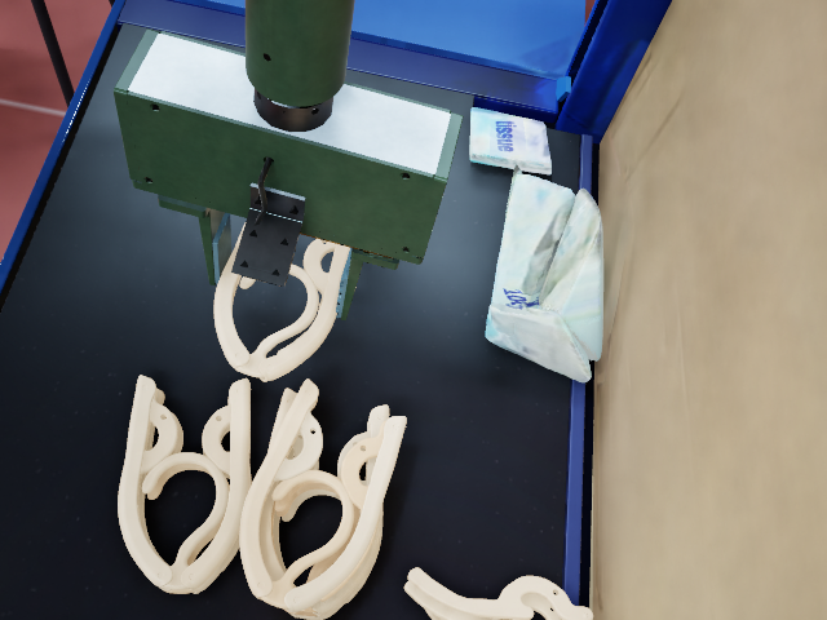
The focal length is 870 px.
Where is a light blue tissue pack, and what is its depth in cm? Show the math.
Pixel: (551, 287)
Edges: (539, 364), (570, 188)
Span in the image = sqrt((570 - 539)^2 + (364 - 188)^2) = 179 px
Actual span: about 12.8 cm
Depth = focal length * actual span / span in the image = 870 * 12.8 / 179 = 62.2 cm
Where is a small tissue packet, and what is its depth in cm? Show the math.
Pixel: (490, 136)
Edges: (470, 134), (548, 147)
Span in the image = sqrt((548 - 470)^2 + (147 - 134)^2) = 79 px
Actual span: about 6.2 cm
Depth = focal length * actual span / span in the image = 870 * 6.2 / 79 = 68.3 cm
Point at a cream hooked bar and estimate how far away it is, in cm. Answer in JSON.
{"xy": [502, 605], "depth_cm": 50.6}
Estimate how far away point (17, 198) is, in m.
1.469
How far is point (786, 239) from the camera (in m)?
0.381
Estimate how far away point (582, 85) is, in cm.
68.7
